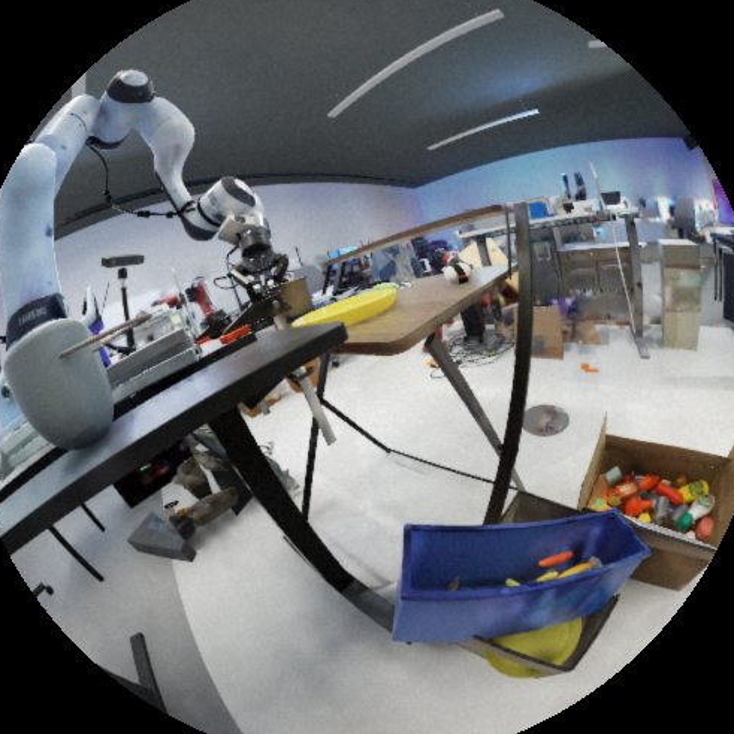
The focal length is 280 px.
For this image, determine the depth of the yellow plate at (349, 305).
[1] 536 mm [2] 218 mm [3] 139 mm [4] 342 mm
1
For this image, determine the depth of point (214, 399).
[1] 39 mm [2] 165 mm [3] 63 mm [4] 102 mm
2
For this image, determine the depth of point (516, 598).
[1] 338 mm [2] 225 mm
2
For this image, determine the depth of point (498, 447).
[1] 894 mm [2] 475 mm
2
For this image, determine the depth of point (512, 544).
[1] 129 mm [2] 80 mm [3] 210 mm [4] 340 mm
4
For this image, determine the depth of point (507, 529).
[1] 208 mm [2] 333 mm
2
